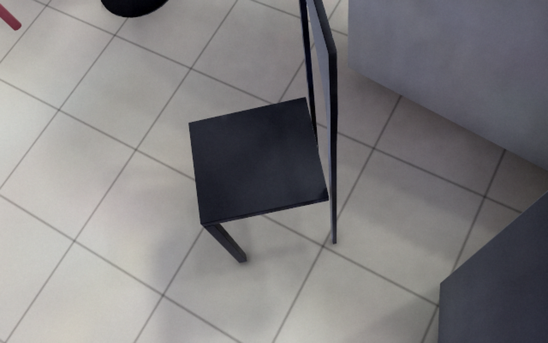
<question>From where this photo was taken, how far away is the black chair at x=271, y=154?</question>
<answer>1106 millimetres.</answer>
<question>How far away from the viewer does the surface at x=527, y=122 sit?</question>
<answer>1322 millimetres.</answer>
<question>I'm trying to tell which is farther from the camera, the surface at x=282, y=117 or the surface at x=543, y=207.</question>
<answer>The surface at x=282, y=117.</answer>
